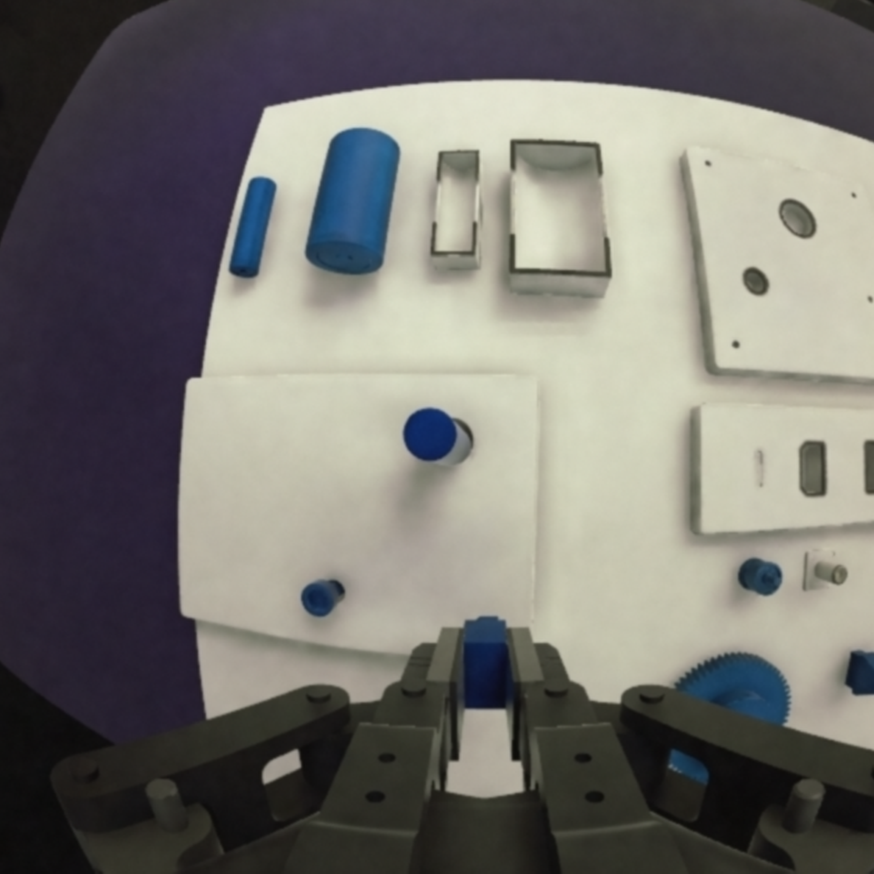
Where does the blue flanged cylinder located at (767,579) sit, left or right, with respect to the gripper? right
Quick one: lateral offset from the jaws to the large blue cylinder located at (351,225)? A rough figure will do. Say it as you would aloud. left: five centimetres
Quick check: the small blue cylinder located at (259,191) or the medium blue peg located at (433,429), which is closer to the claw? the medium blue peg
how far to the small blue block located at (866,665) from the fingertips
A rough figure will do. Say it as you would aloud. eighteen centimetres
What depth does the camera see the large blue cylinder located at (351,225) at? A rough figure will do. Say it as you would aloud. seventeen centimetres
From the wrist camera's point of view, how high or low is the large blue cylinder located at (351,225) relative to the gripper's aim? A rough figure will do. Say it as you would aloud. up: fifteen centimetres
Gripper frame: the blue flanged cylinder located at (767,579)'s up/down offset from the tool axis? A rough figure will do. Say it as you would aloud. up: one centimetre
